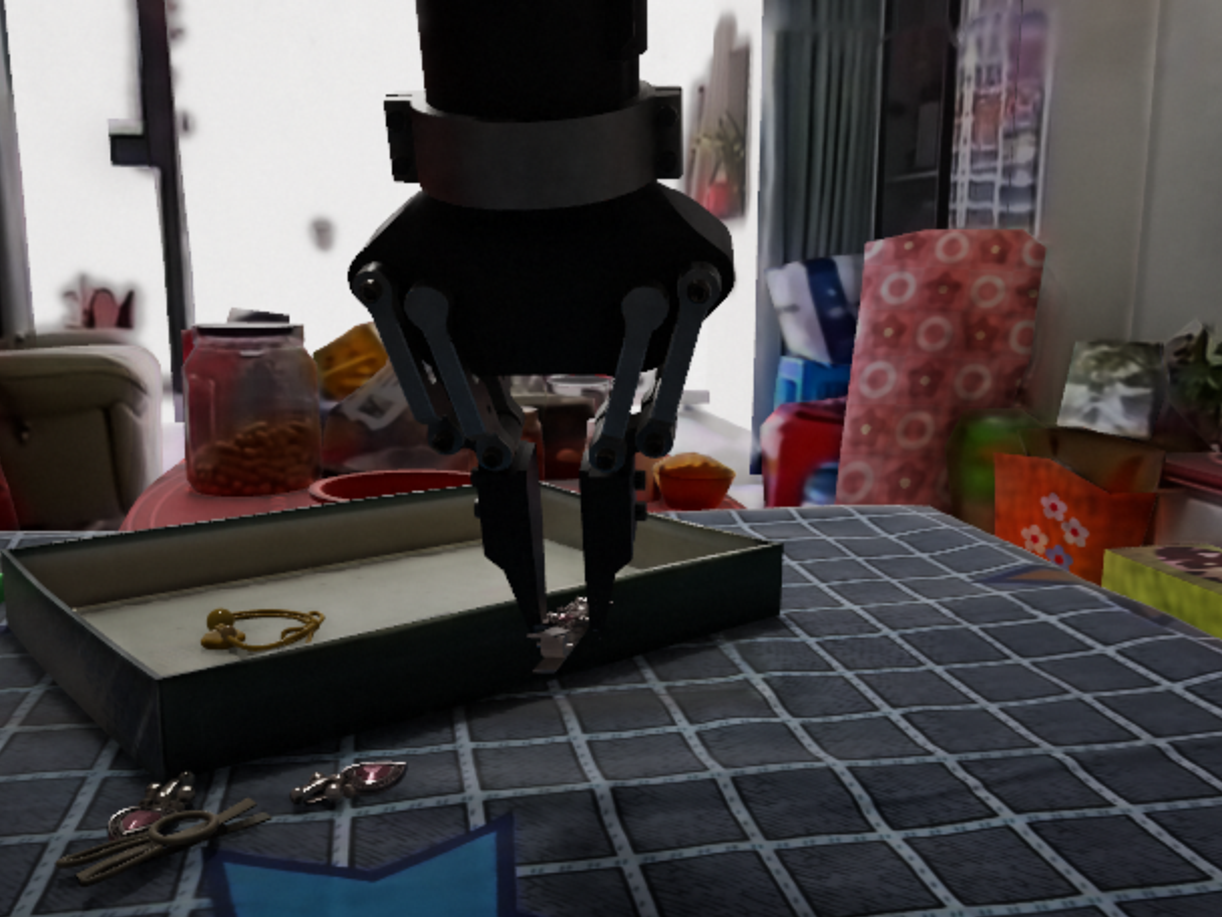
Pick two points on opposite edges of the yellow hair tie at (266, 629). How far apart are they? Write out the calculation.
Physical size: about 4.6 cm
Edge pixels: (207, 628), (315, 631)
Size in the image = sqrt((315 - 207)^2 + (631 - 628)^2) = 108 px
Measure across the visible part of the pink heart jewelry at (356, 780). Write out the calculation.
Physical size: about 3.7 cm
Edge pixels: (289, 792), (405, 773)
Size in the image = sqrt((405 - 289)^2 + (792 - 773)^2) = 118 px
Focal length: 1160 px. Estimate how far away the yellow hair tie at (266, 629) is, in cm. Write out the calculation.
Depth = focal length * physical size / size in the image = 1160 * 4.6 / 108 = 49.4 cm
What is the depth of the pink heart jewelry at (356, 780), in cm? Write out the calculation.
Depth = focal length * physical size / size in the image = 1160 * 3.7 / 118 = 36.4 cm
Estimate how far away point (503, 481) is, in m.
0.31
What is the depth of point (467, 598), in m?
0.55
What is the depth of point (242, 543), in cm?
58.1
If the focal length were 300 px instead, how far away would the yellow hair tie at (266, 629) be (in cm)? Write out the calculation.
Depth = focal length * physical size / size in the image = 300 * 4.6 / 108 = 12.8 cm
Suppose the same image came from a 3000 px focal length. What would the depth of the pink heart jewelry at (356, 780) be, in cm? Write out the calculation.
Depth = focal length * physical size / size in the image = 3000 * 3.7 / 118 = 94.1 cm
